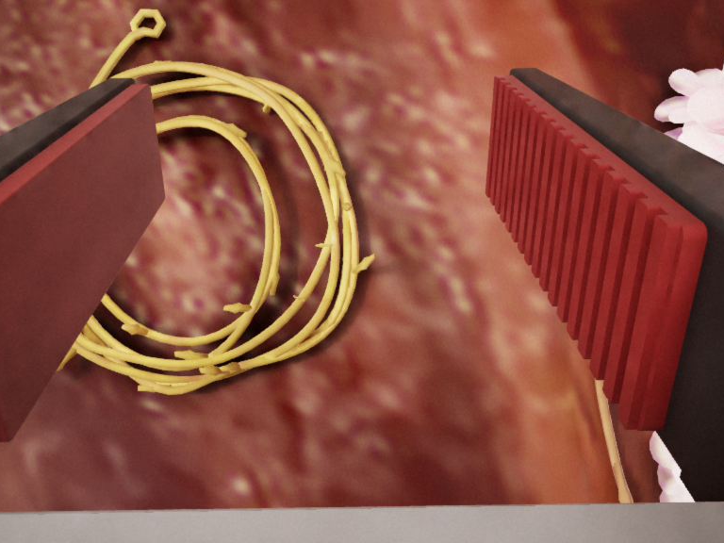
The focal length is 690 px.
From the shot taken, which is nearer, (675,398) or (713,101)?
(675,398)

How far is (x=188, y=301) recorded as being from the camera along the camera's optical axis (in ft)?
0.83

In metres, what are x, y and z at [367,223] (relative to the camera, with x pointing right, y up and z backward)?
(0.002, 0.018, -0.262)

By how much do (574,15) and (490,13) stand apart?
0.03 meters

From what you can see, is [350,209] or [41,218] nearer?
[41,218]

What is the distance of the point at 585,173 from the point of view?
0.08 metres

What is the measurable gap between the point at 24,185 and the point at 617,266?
2.37 inches

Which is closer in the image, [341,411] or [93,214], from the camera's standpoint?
[93,214]

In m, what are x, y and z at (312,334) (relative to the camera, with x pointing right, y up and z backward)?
(-0.018, -0.023, -0.252)

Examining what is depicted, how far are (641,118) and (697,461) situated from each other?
239 millimetres

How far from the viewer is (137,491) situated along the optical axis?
0.25 meters

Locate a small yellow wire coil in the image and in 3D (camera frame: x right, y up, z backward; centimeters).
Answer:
[170, 384], at (-6.9, -4.1, -24.6)

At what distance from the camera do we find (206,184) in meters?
0.26

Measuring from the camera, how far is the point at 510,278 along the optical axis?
0.27 metres

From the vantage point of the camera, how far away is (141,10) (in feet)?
0.83

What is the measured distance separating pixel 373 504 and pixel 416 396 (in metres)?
0.04

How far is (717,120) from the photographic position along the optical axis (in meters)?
0.23

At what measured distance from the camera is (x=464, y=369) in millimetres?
262
